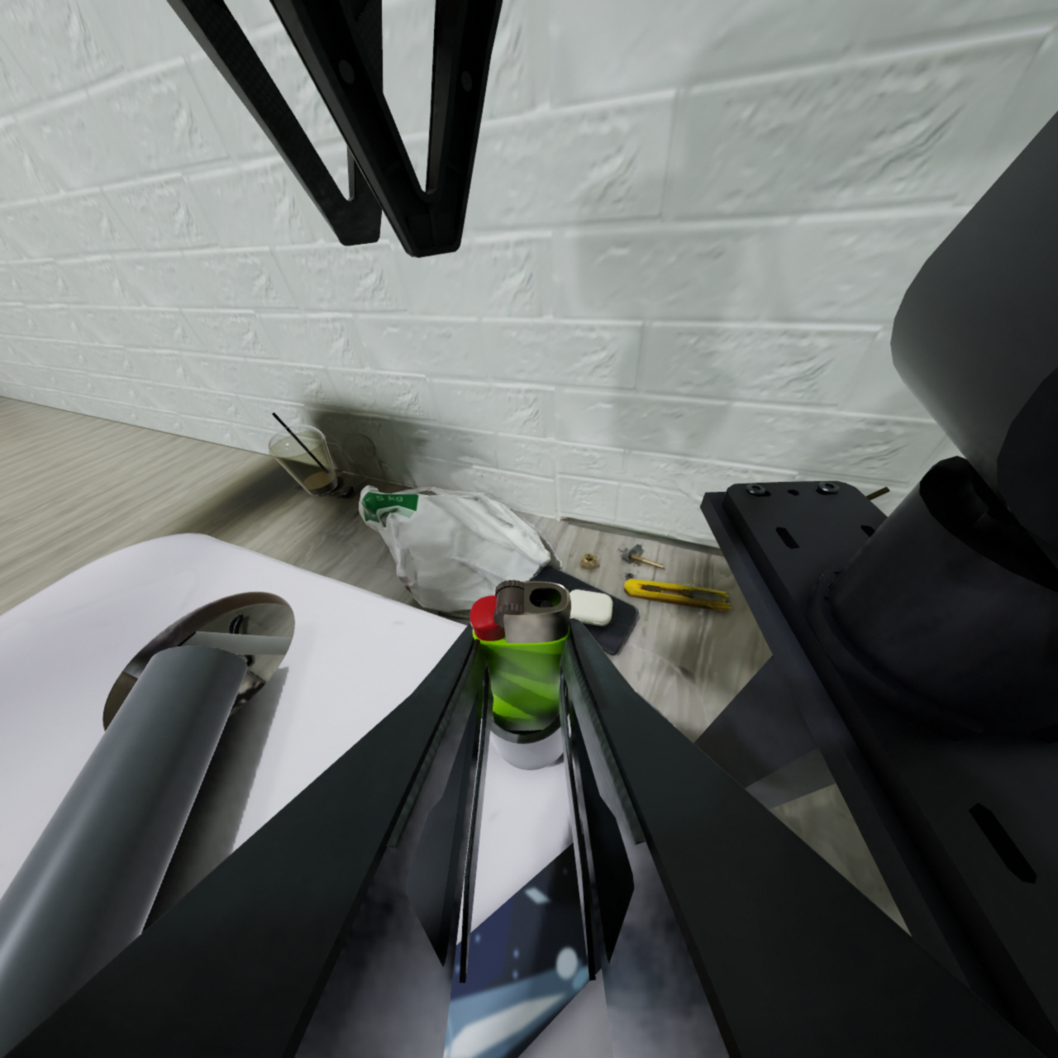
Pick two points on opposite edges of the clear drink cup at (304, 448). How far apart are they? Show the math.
Actual span ≈ 9.4 cm
Edge pixels: (285, 468), (321, 432)
Apparent span = sqrt((321 - 285)^2 + (468 - 432)^2) = 51 px
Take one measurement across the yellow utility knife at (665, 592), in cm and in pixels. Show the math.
Actual span ≈ 13.1 cm
Edge pixels: (624, 586), (724, 601)
Apparent span = sqrt((724 - 624)^2 + (601 - 586)^2) = 101 px
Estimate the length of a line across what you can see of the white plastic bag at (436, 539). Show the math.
Actual span ≈ 18.8 cm
Edge pixels: (396, 564), (499, 502)
Apparent span = sqrt((499 - 396)^2 + (564 - 502)^2) = 120 px
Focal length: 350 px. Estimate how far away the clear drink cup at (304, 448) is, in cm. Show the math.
Depth = focal length * actual span / apparent span = 350 * 9.4 / 51 = 64.5 cm
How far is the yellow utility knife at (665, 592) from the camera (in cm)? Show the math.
Depth = focal length * actual span / apparent span = 350 * 13.1 / 101 = 45.4 cm
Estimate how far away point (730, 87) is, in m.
0.250
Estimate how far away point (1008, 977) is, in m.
0.077
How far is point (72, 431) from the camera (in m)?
1.025
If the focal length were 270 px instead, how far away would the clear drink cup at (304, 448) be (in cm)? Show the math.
Depth = focal length * actual span / apparent span = 270 * 9.4 / 51 = 49.8 cm
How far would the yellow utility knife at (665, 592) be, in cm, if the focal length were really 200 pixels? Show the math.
Depth = focal length * actual span / apparent span = 200 * 13.1 / 101 = 25.9 cm
